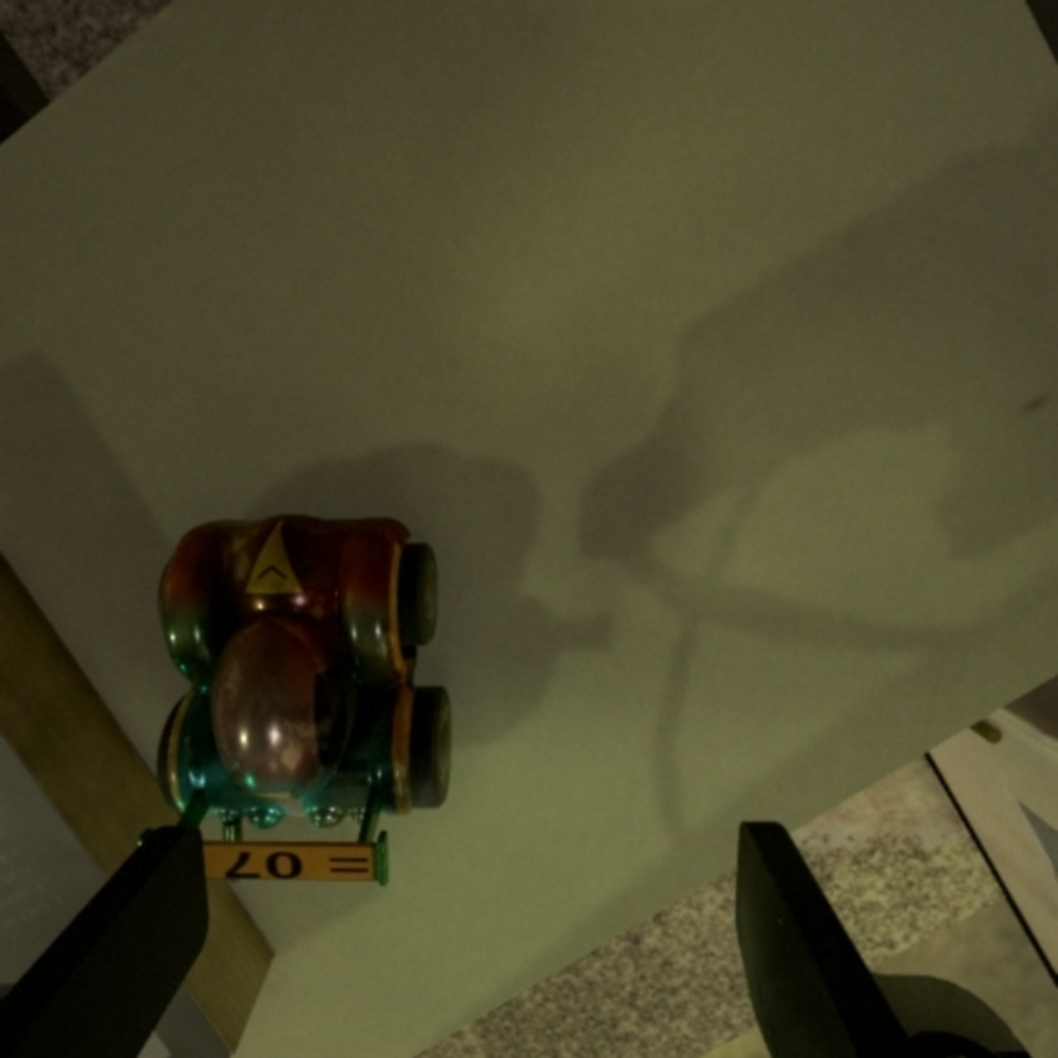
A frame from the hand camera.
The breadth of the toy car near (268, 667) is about 6.1 cm.
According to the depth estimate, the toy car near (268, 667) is 12.9 cm from the camera.
